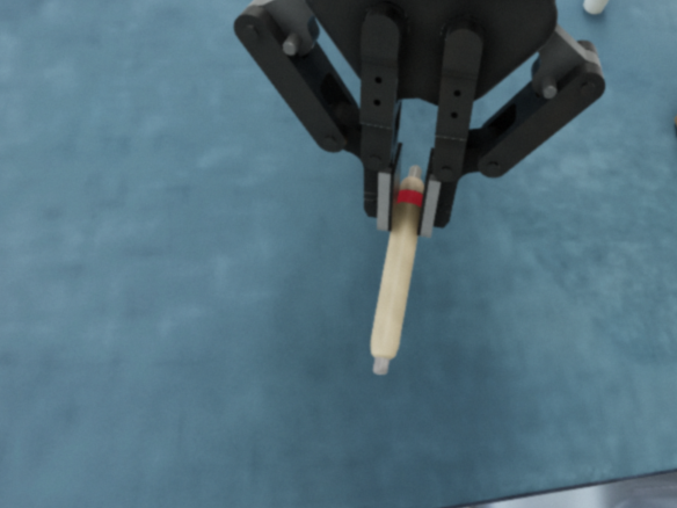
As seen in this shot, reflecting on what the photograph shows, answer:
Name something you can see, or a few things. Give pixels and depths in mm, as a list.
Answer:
- beige pen-like stick [403, 217]: 236 mm

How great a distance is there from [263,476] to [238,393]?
0.149 ft

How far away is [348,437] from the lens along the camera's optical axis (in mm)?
299

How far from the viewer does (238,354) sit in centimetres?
32.2

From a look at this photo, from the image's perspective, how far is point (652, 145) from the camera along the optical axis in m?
0.328

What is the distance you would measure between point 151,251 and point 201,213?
35mm

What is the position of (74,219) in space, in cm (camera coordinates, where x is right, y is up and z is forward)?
(-15.1, 2.5, 36.0)

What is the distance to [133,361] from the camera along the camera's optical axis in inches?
12.92

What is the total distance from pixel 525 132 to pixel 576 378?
18.1 centimetres

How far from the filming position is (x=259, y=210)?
348 mm

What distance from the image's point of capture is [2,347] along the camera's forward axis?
0.340 metres

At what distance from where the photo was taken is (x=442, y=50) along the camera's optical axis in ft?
0.533

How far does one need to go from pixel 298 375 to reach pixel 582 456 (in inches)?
6.62

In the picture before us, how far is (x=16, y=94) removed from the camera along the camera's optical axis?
39.5cm

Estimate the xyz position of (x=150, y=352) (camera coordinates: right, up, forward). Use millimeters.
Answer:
(-97, -52, 329)
